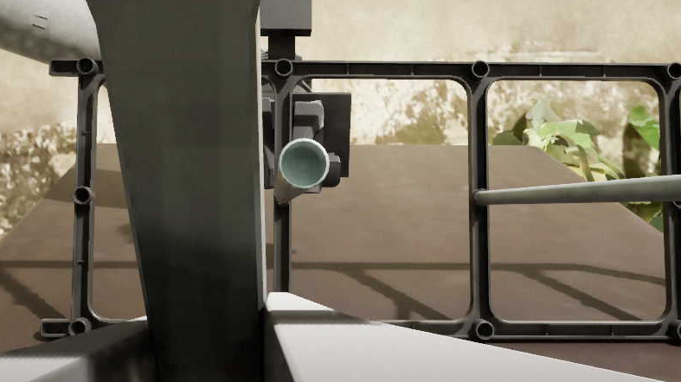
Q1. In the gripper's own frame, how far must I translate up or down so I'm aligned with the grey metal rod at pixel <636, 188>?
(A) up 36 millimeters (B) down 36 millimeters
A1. B

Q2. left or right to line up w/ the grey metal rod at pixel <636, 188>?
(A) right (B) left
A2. A

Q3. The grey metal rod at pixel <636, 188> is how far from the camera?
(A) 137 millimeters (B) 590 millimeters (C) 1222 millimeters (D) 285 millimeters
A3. D

